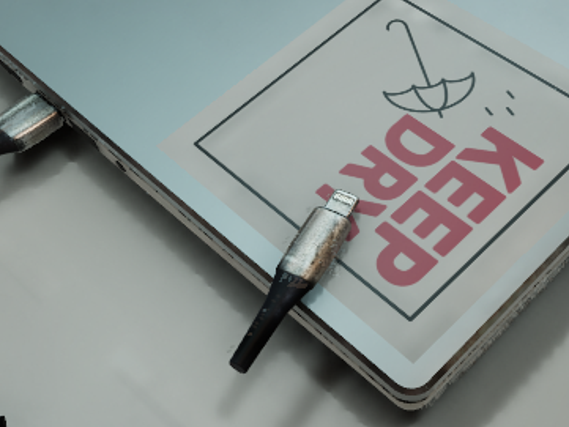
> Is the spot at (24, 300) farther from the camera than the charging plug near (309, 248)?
Yes
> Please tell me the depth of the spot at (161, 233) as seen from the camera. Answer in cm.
24.4 centimetres
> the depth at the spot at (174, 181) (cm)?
22.6 centimetres
